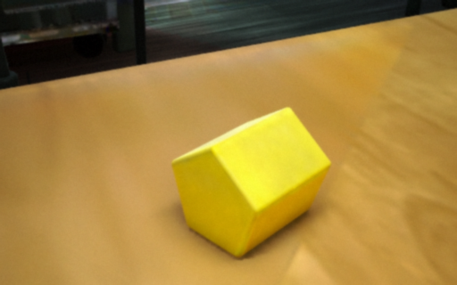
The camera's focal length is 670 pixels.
I'm curious how wide the yellow block is. -> 5.4 centimeters
